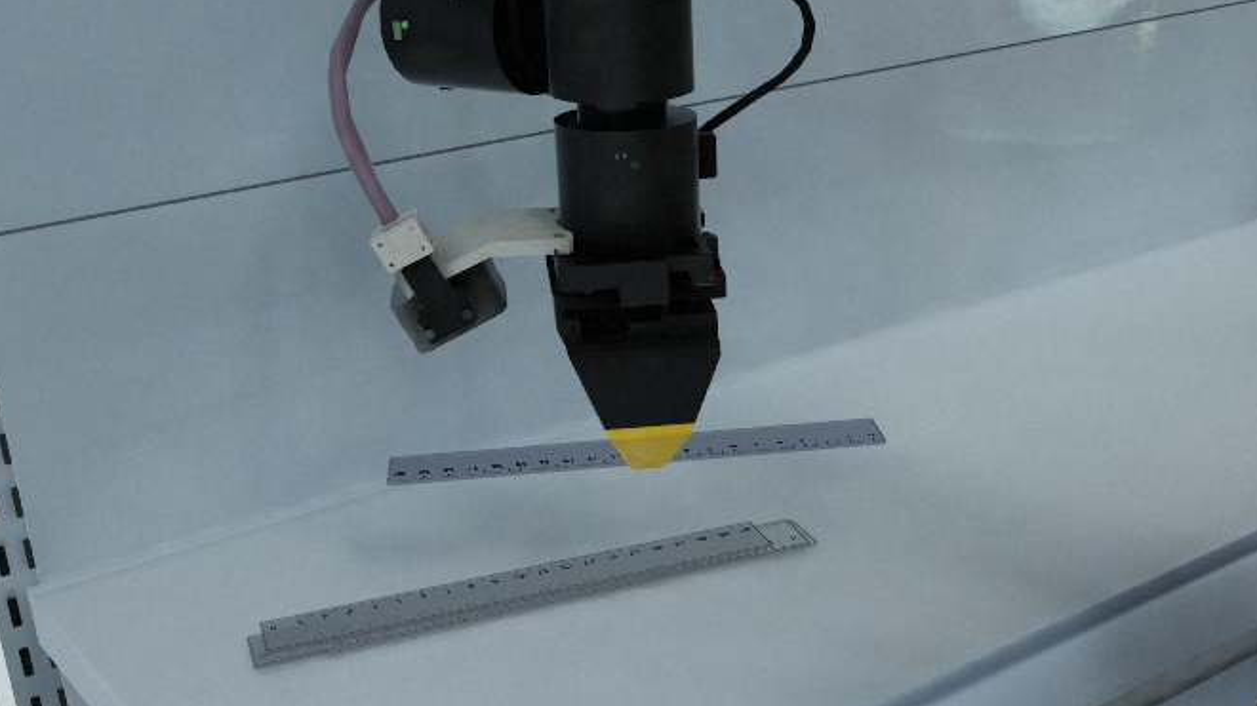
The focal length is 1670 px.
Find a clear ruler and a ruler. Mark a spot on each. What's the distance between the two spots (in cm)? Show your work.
Clear ruler: pixel (637, 564), depth ≈ 69.5 cm
Ruler: pixel (444, 463), depth ≈ 70.3 cm
Offset in the image plane ≈ 9.2 cm
Depth offset = 70.3 - 69.5 = 0.8 cm
Distance = √(offset in the image plane² + depth offset²) = √(9.2² + 0.8²) = 9.2 cm
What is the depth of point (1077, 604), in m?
0.651
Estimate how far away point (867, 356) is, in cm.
96.1
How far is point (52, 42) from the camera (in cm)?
69.6
